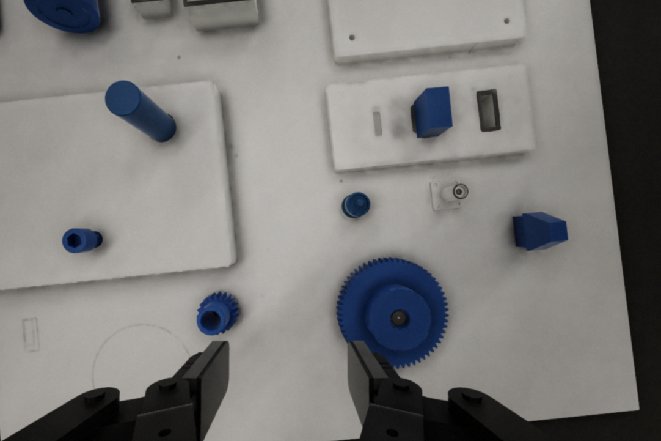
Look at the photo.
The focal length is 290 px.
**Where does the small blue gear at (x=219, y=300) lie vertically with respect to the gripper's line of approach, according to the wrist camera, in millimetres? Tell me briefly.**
21 mm up in the wrist view.

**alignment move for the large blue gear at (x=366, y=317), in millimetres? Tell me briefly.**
Translate 42 mm right and 12 mm up.

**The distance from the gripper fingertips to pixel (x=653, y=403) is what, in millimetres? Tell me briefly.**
235 mm away.

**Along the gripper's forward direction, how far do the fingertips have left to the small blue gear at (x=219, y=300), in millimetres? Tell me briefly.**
34 mm along the approach axis.

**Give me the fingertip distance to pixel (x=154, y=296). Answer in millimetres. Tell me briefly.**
The gap is 96 mm.

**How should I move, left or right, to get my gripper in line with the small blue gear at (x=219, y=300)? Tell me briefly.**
Going by the photo, left.

